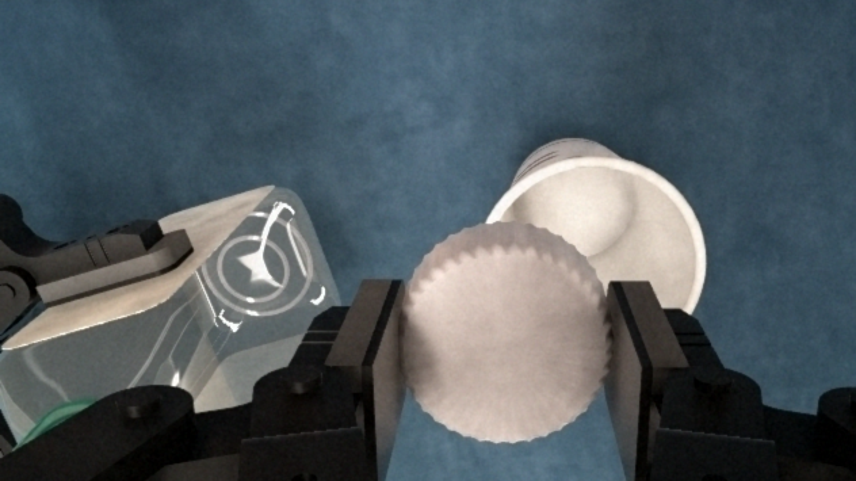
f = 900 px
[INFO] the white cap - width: 3.5 centimetres
